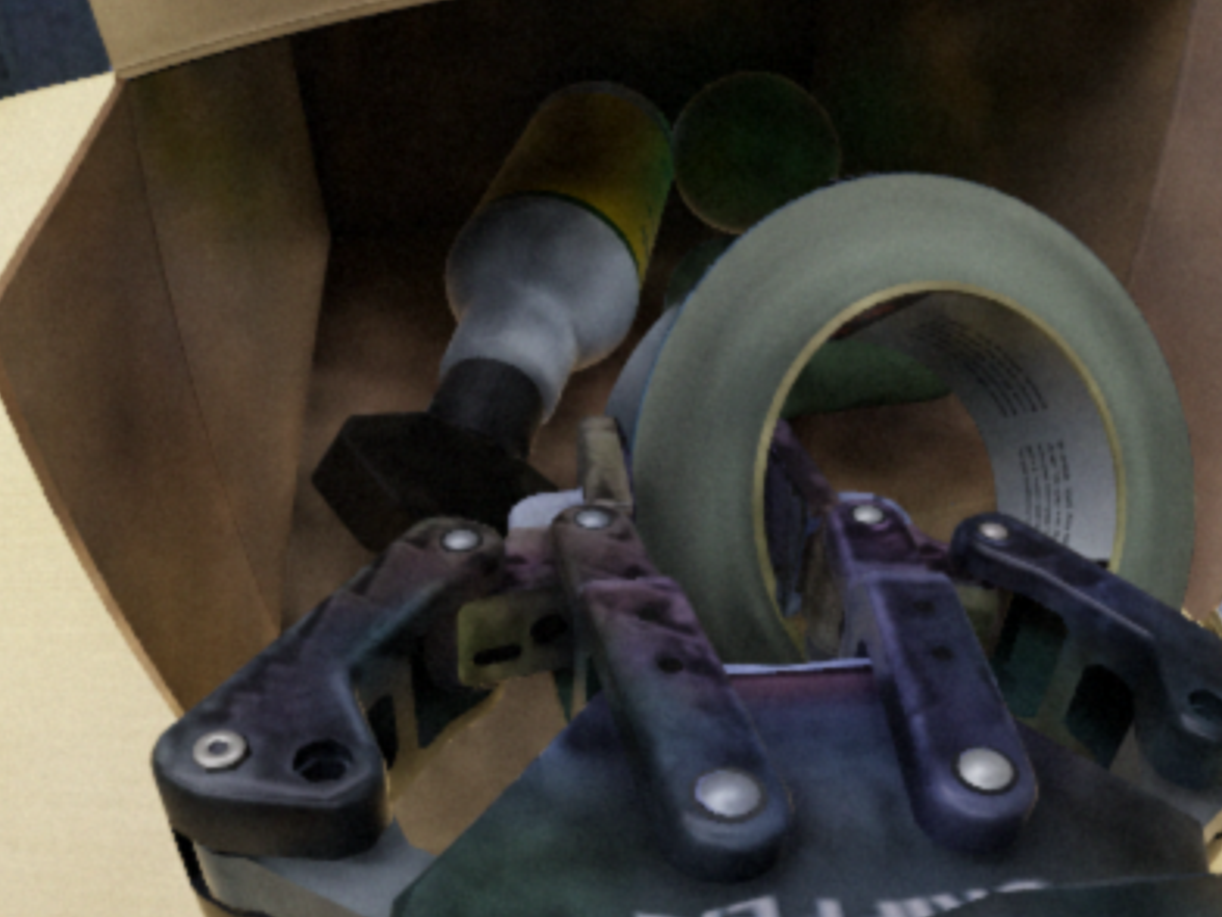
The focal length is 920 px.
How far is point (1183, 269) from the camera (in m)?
0.190
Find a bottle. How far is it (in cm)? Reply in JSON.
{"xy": [559, 313], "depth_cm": 27.3}
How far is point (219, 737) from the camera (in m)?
0.083
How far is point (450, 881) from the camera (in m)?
0.073
